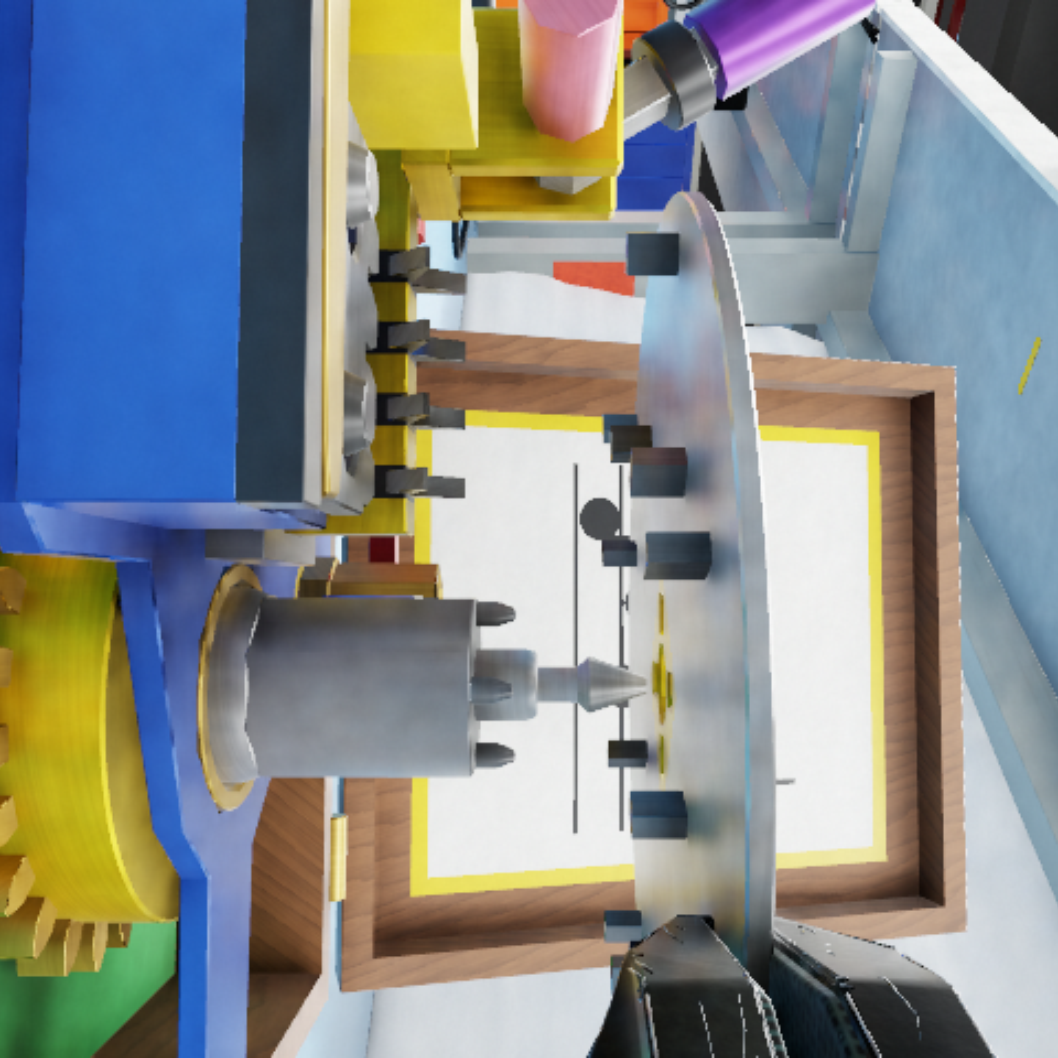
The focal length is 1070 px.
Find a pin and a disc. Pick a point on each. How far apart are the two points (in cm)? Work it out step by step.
Pin: pixel (578, 67), depth ≈ 12.3 cm
Disc: pixel (704, 715), depth ≈ 10.8 cm
Difference across the image ≈ 7.3 cm
Depth difference = 12.3 - 10.8 = 1.5 cm
Total distance = sqrt(difference across the image^2 + depth difference^2) = sqrt(7.3^2 + 1.5^2) = 7.5 cm
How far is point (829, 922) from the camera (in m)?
0.270
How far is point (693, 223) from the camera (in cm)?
11.7
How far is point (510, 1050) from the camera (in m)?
0.545
